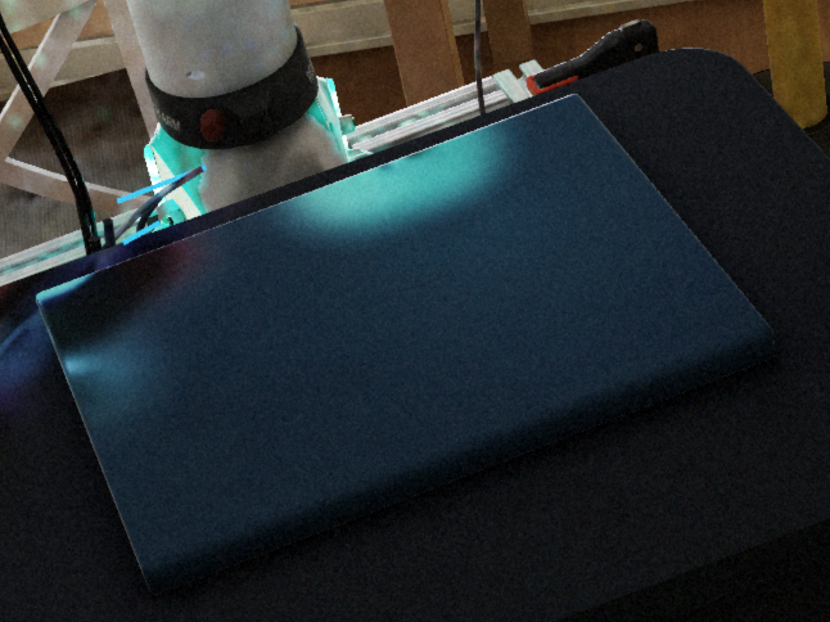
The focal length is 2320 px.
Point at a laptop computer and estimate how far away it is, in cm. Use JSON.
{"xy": [459, 271], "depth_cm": 133.5}
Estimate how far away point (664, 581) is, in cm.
115.4
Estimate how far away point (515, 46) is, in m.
3.23
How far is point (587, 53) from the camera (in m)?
1.81
